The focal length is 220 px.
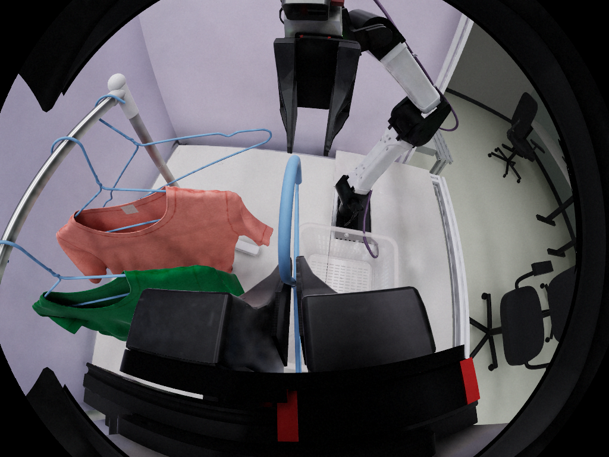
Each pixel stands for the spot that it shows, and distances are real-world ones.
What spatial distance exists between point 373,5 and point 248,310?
0.73 m

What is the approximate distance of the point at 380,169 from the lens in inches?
20.30

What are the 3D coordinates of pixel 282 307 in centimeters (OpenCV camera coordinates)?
(-0.9, 3.4, 9.2)

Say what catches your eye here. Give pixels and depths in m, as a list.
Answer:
- plastic basket [386,247]: 0.575 m
- blue hanger [54,274]: 0.147 m

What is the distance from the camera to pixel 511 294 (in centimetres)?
88.1

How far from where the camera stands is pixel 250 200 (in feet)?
2.41

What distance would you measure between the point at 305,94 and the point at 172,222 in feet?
0.96

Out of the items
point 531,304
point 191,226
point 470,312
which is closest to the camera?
point 191,226

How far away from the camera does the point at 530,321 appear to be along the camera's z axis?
79.1 cm

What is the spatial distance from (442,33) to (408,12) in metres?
0.12

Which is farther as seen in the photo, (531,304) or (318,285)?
(531,304)

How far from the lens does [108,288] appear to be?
0.24 metres

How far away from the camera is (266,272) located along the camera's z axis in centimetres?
62.1

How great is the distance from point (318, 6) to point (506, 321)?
4.896 feet

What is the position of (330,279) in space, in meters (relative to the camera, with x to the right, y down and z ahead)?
(0.072, 0.141, 0.611)

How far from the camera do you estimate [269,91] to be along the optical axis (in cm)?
67.6

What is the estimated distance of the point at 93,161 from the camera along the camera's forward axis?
0.44 meters

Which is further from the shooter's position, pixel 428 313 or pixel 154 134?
pixel 154 134
